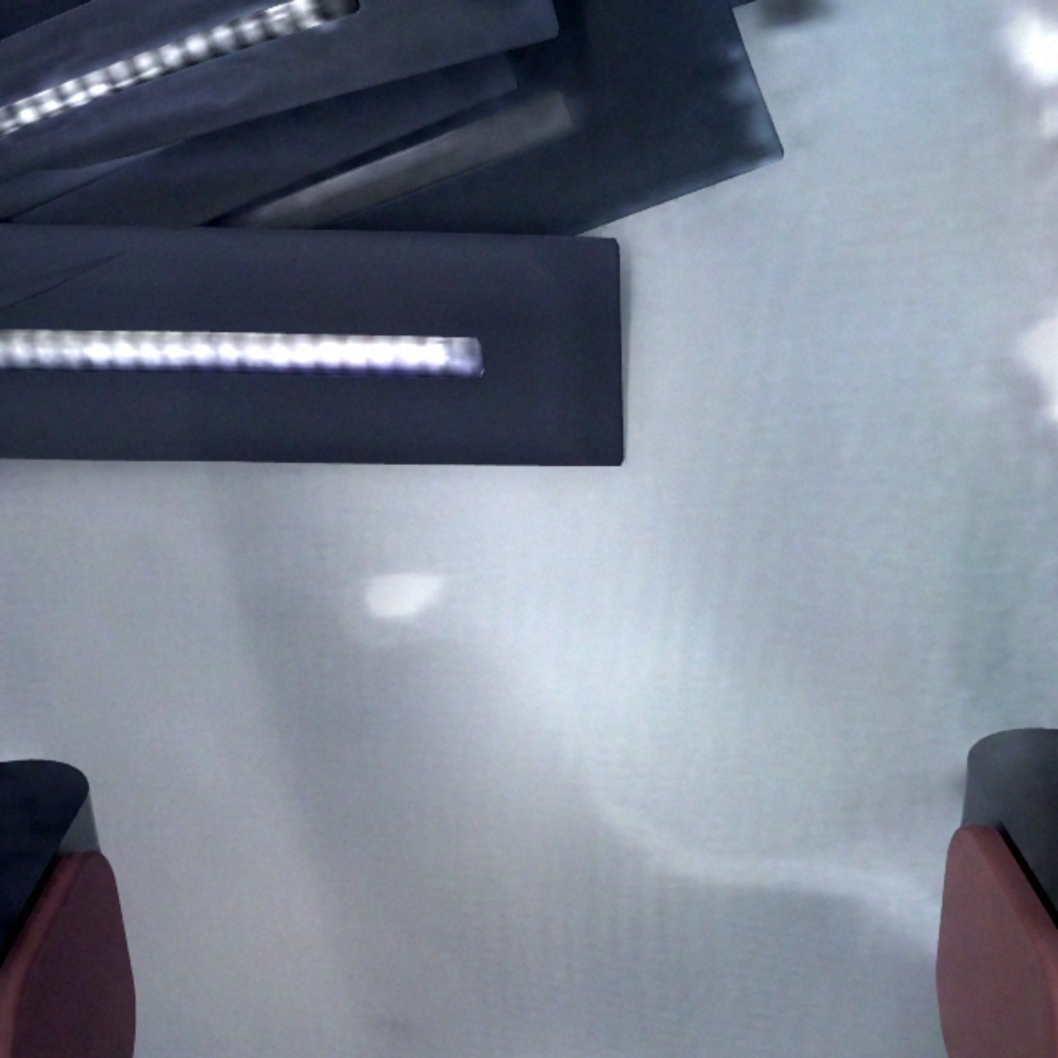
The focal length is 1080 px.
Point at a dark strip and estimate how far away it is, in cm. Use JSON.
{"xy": [376, 379], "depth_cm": 16.2}
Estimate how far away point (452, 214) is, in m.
0.154
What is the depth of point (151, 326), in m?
0.162
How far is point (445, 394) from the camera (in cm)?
16.1
